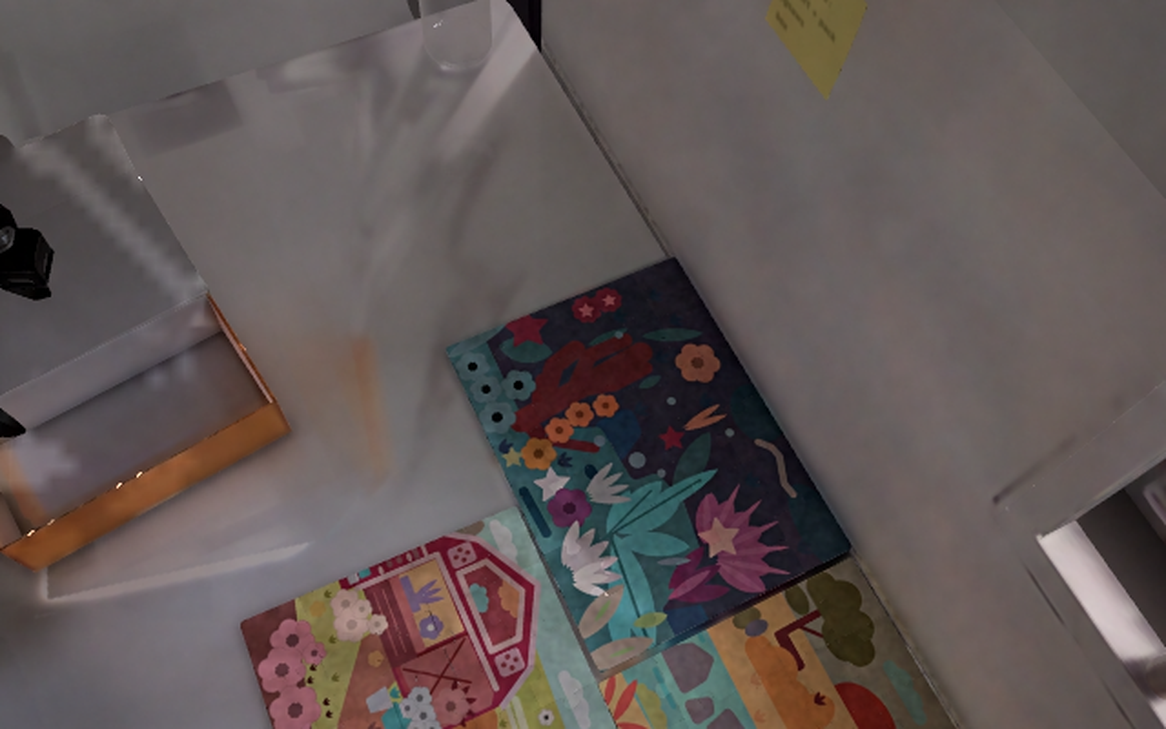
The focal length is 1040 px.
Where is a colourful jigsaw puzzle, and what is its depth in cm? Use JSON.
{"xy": [414, 657], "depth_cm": 79.7}
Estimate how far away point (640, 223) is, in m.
0.986
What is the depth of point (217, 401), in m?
0.882
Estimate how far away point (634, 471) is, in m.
0.872
